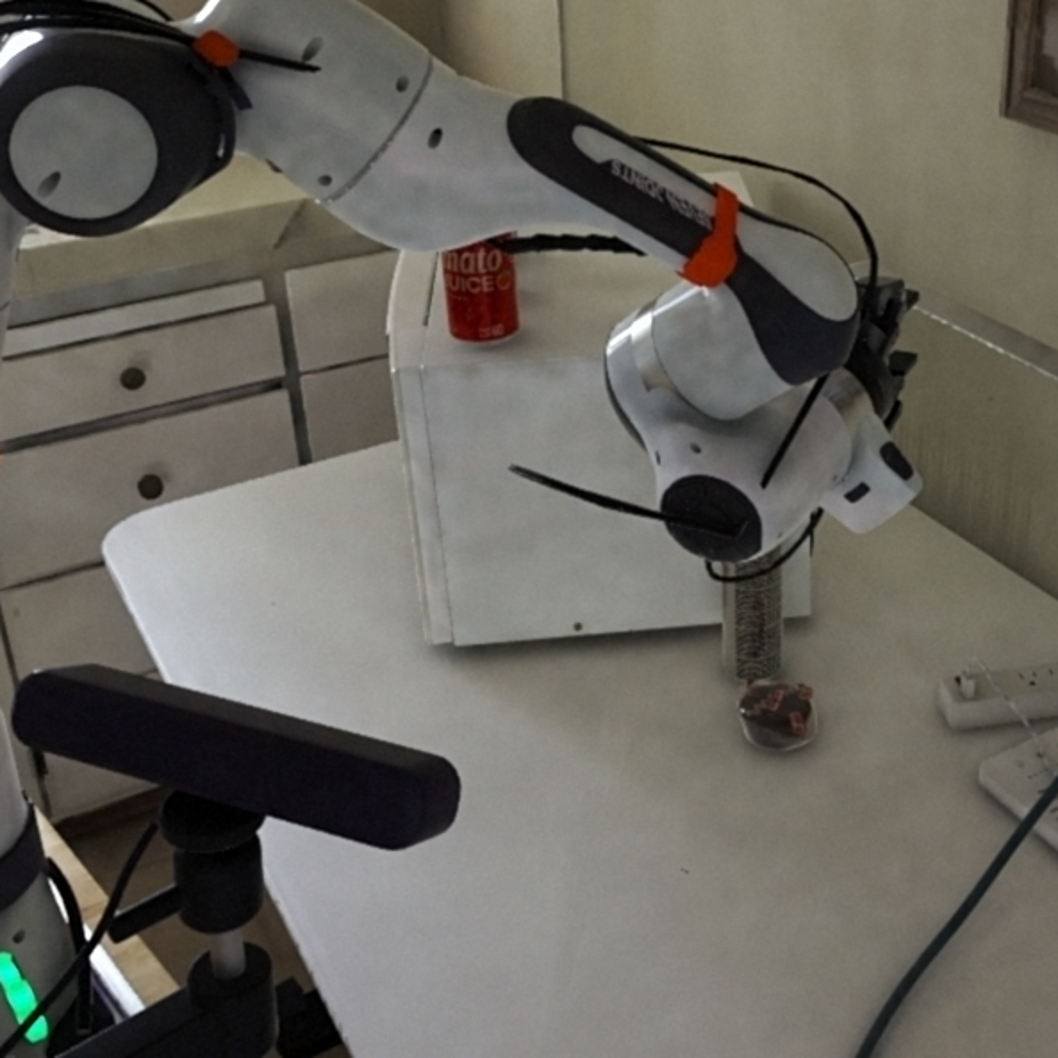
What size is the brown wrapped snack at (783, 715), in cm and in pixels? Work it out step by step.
Physical span ≈ 6.7 cm
Edge pixels: (740, 715), (816, 715)
Apparent span = 816 - 740 = 76 px
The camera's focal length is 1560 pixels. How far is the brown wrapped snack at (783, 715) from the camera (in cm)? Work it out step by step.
Distance = focal length * physical span / apparent span = 1560 * 6.7 / 76 = 137.5 cm
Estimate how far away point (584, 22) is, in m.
2.28
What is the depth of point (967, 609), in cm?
156.9
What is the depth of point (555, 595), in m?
1.49
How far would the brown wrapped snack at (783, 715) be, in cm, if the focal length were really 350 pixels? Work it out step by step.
Distance = focal length * physical span / apparent span = 350 * 6.7 / 76 = 30.9 cm
